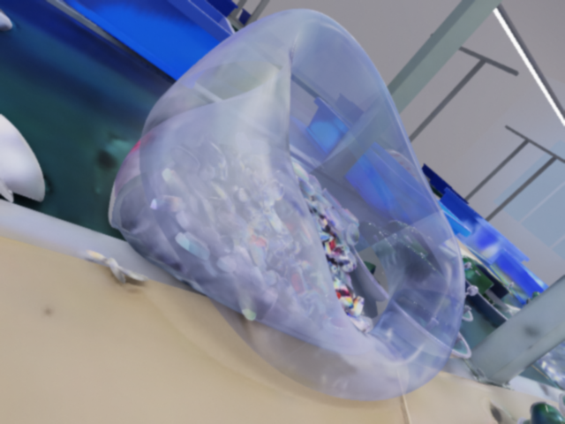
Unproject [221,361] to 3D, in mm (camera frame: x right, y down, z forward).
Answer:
(-30, 74, 201)

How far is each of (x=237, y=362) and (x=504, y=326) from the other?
0.383 metres

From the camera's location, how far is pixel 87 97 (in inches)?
14.07

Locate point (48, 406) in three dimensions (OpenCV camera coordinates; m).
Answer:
(-0.076, 0.063, 0.132)

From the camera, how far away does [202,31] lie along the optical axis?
53.7 centimetres

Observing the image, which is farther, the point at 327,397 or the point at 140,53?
the point at 140,53

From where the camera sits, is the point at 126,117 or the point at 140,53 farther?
the point at 140,53

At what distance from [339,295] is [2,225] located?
0.215 m

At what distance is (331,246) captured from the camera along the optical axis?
1.213 feet

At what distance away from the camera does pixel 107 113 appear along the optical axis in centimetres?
35.9

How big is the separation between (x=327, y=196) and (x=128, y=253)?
0.703 ft

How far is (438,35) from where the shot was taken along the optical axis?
703 millimetres

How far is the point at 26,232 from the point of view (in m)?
0.187

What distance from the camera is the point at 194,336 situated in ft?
0.663

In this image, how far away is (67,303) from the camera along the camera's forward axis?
6.60 inches

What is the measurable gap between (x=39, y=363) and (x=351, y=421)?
0.169 meters
